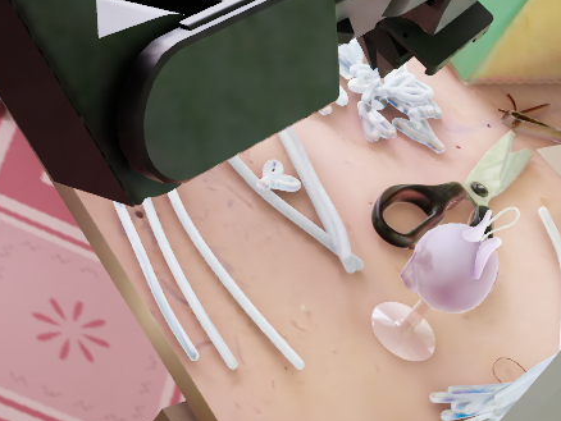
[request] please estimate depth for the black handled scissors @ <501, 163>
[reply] 151 cm
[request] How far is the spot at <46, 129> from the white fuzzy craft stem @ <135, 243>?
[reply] 24 cm
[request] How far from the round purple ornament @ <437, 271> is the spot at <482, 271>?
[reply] 3 cm
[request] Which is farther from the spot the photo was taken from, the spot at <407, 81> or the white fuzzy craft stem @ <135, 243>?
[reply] the spot at <407, 81>
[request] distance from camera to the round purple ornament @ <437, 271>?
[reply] 126 cm
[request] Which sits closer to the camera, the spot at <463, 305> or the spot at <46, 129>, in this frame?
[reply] the spot at <46, 129>
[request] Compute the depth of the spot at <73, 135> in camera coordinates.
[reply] 101 cm
